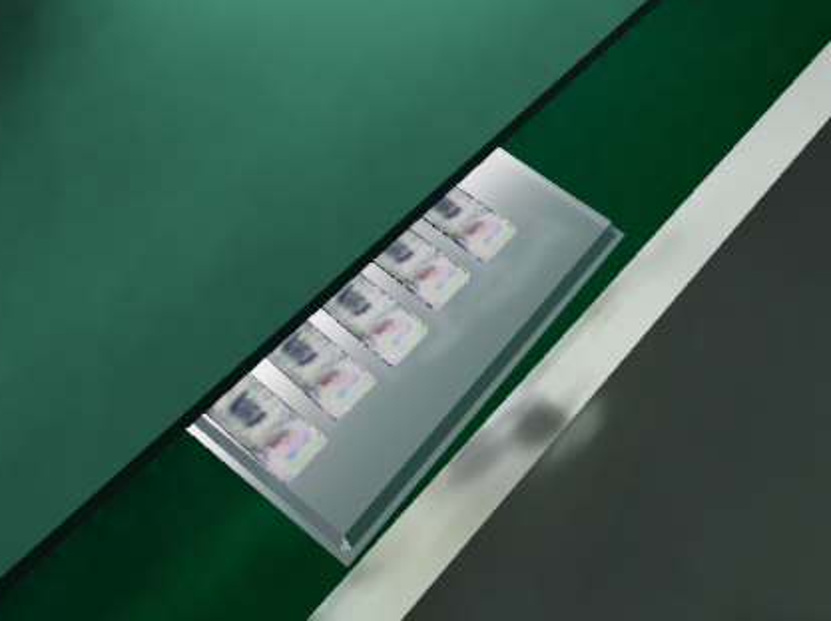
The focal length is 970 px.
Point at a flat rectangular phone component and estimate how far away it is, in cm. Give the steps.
Position in the image: (246, 405)
Edges: (247, 449), (288, 404)
Size in the image = √((288 − 247)² + (449 − 404)²) = 61 px
Physical size ≈ 6.0 cm
Distance = focal length × physical size / size in the image = 970 × 6.0 / 61 = 95.4 cm
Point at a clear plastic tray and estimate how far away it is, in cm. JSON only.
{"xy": [349, 508], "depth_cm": 95.7}
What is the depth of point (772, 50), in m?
1.36
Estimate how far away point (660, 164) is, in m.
1.25
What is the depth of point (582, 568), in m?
0.97
